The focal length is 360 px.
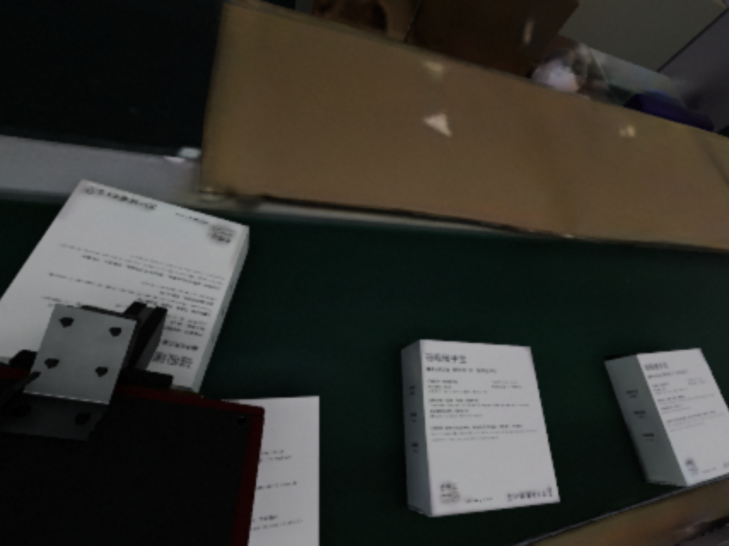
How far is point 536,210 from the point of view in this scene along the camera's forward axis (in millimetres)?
470

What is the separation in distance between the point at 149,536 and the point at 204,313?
167mm

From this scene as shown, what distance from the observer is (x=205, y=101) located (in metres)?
0.40

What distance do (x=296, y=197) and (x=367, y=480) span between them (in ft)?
0.87

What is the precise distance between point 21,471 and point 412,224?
1.130ft

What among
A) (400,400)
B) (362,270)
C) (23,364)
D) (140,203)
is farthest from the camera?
(362,270)

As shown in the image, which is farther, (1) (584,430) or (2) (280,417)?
(1) (584,430)

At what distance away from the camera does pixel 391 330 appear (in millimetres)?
353

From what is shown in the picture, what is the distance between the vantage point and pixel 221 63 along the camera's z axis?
16.27 inches

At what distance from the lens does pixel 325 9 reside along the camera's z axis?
929 mm

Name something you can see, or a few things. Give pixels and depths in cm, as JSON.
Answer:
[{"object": "small white box", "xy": [449, 439], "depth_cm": 28.2}, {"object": "brown cardboard sheet", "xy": [415, 121], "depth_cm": 47.3}]

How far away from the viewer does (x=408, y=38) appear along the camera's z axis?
1.01 metres

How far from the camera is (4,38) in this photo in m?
0.36

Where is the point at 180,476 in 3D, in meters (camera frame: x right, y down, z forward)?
(-0.067, 0.075, 0.136)

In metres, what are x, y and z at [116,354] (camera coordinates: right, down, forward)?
(-0.097, 0.032, 0.150)

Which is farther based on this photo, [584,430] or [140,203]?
[584,430]

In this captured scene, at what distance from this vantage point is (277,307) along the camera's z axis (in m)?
0.33

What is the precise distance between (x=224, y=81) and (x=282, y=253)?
0.21 metres
